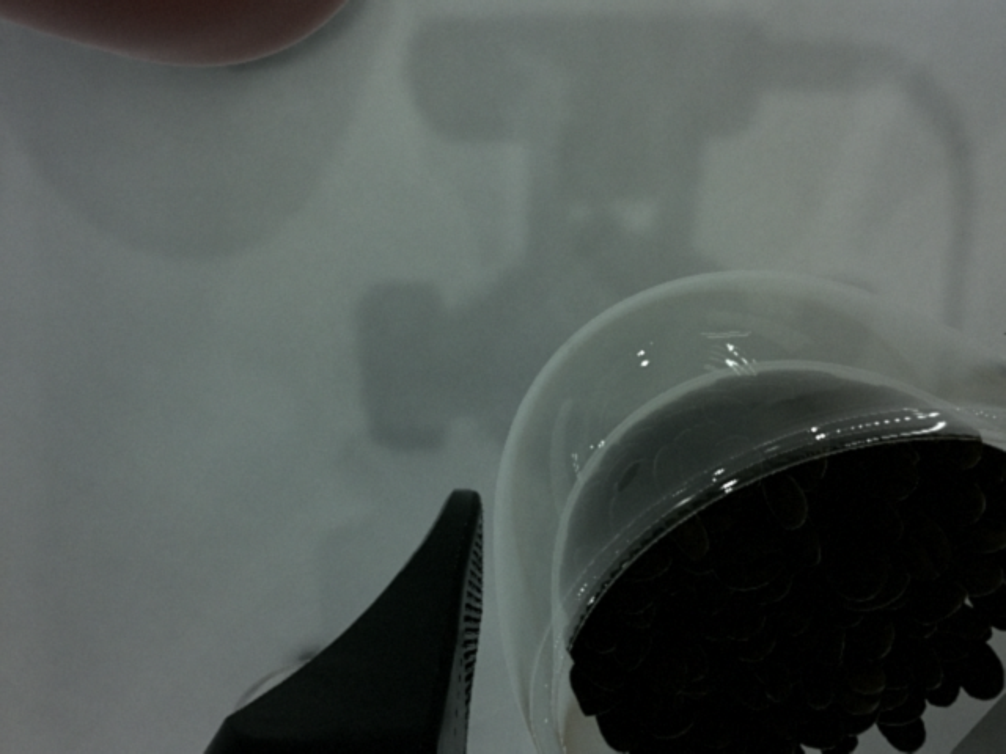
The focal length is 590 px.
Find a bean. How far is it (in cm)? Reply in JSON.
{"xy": [984, 577], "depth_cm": 8.6}
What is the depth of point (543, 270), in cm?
17.5
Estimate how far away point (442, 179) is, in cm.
16.3
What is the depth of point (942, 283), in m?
0.180
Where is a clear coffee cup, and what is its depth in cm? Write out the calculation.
Pixel: (626, 413)
Opposite edges: (500, 620), (900, 304)
Span in the image = √((900 - 500)² + (620 - 304)²) = 510 px
True span ≈ 7.2 cm
Depth = focal length · true span / span in the image = 590 · 7.2 / 510 = 8.3 cm
